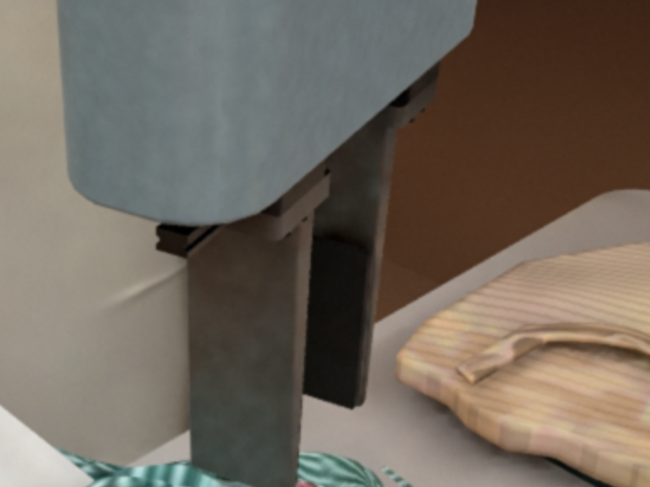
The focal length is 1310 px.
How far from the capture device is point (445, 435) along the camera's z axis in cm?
60.1

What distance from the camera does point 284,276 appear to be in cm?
30.7

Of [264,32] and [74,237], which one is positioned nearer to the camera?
[264,32]

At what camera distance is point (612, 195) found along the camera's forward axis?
83.8 centimetres

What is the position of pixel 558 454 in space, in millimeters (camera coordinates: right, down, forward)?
(101, 91, 562)

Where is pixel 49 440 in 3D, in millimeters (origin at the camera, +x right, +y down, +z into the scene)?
(-155, 111, 742)

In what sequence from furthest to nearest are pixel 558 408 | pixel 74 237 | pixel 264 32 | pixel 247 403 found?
1. pixel 74 237
2. pixel 558 408
3. pixel 247 403
4. pixel 264 32

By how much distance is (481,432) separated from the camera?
571 mm

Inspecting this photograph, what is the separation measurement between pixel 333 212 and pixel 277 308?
51 mm

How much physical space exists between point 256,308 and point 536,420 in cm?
27.5

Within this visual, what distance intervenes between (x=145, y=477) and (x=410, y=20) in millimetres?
203

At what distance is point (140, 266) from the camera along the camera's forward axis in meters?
0.750

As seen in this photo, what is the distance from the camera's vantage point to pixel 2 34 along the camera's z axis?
686 mm

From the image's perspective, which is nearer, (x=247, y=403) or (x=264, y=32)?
(x=264, y=32)

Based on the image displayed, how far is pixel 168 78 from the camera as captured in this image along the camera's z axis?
0.237 m

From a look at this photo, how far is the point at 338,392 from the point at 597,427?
8.67 inches

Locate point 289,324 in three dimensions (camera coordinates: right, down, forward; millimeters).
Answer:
(-8, 20, 314)

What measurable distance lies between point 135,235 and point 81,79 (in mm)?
503

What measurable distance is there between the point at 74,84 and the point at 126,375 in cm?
52.7

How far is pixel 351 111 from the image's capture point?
28.9 centimetres

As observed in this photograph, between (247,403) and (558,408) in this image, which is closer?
(247,403)

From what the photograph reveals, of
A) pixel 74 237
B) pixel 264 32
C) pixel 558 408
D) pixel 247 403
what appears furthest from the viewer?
pixel 74 237

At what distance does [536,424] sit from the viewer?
0.559m
